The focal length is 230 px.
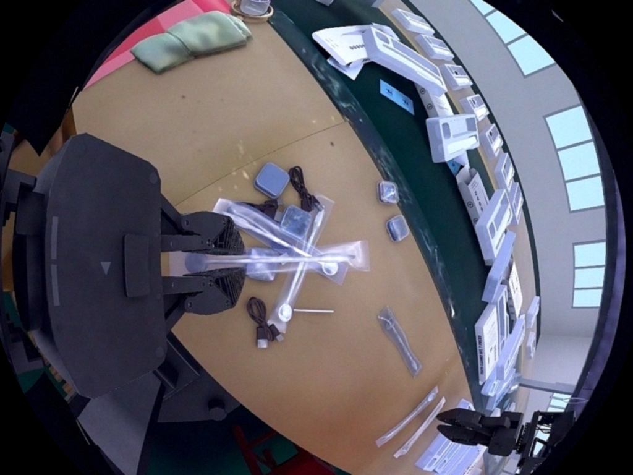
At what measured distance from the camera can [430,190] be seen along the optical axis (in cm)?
42.6

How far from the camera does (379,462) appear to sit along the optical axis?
312 mm

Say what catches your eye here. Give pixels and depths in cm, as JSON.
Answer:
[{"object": "green folded cloth", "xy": [169, 48], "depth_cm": 20.8}, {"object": "empty tray", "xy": [393, 63], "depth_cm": 36.2}, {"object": "white tray", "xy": [501, 326], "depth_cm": 53.6}]

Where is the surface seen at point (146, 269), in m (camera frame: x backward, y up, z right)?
(-0.064, -0.011, -0.060)

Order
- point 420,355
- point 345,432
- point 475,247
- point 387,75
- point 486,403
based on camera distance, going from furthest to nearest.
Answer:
point 486,403, point 475,247, point 387,75, point 420,355, point 345,432

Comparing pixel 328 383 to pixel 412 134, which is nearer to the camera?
pixel 328 383

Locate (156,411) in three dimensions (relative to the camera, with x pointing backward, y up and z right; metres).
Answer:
(-0.268, -0.331, -0.305)

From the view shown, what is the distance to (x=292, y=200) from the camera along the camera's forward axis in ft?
0.947

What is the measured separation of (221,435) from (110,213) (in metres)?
1.375

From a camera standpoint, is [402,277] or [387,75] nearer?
[402,277]

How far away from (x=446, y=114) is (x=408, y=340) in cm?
52.9

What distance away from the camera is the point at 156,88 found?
0.213 meters

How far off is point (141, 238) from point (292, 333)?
24.2 cm

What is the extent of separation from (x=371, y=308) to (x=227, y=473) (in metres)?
1.503

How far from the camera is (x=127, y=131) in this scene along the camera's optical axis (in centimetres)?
19.7

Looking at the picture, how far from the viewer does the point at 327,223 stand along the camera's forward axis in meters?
0.307

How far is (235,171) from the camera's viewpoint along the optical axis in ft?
0.851

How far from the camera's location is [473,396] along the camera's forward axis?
0.484m
